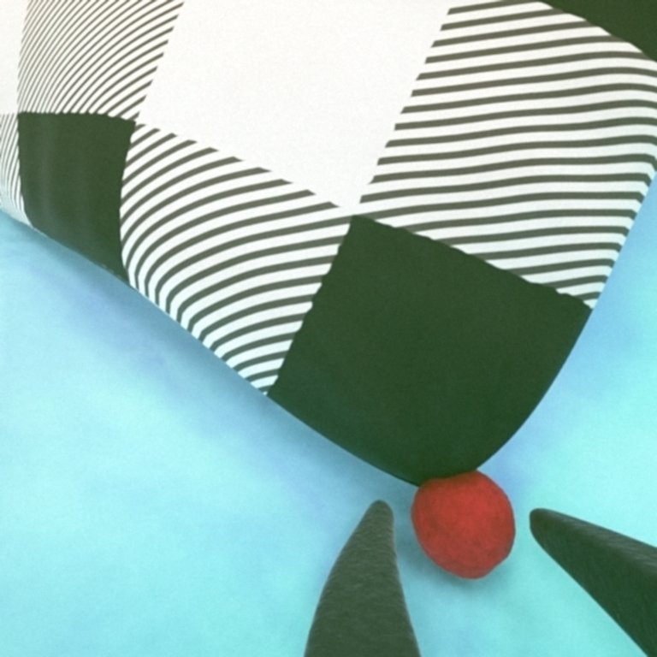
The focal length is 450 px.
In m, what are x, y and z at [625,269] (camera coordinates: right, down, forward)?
(0.139, -0.028, 0.211)

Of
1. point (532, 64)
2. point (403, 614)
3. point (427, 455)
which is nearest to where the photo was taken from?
point (403, 614)

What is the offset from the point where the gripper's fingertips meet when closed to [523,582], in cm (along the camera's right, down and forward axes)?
(2.3, 2.5, 0.5)

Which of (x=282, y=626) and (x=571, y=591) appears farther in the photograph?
(x=571, y=591)

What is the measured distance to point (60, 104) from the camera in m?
0.162

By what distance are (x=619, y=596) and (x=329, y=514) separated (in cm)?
8.4

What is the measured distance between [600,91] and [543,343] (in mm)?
66

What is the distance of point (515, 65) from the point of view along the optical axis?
0.372 feet

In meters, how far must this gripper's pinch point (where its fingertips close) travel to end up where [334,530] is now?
0.040

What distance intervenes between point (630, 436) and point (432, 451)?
127 mm

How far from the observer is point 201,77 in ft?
0.421

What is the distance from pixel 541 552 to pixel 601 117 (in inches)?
5.61

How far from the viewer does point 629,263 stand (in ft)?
0.692

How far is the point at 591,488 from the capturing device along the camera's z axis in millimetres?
194

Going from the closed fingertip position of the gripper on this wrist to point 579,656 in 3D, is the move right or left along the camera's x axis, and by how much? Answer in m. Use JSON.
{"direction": "right", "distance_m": 0.033}

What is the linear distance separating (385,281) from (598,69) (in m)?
0.075

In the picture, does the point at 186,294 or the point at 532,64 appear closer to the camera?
the point at 532,64

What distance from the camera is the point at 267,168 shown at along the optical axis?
0.121 meters

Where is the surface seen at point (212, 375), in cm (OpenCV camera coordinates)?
(-5.1, 2.0, 19.8)

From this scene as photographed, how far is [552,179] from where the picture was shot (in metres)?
0.114

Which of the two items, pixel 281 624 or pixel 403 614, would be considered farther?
pixel 281 624

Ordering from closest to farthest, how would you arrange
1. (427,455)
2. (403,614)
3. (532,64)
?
(403,614), (532,64), (427,455)

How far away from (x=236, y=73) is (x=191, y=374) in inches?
4.67

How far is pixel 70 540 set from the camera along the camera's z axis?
12.5cm

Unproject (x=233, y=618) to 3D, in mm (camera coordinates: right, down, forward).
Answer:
(-25, 76, 119)

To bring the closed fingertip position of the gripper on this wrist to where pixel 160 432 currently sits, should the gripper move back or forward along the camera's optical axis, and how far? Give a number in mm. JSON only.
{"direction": "forward", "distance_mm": 19}

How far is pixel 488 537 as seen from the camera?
0.419 feet
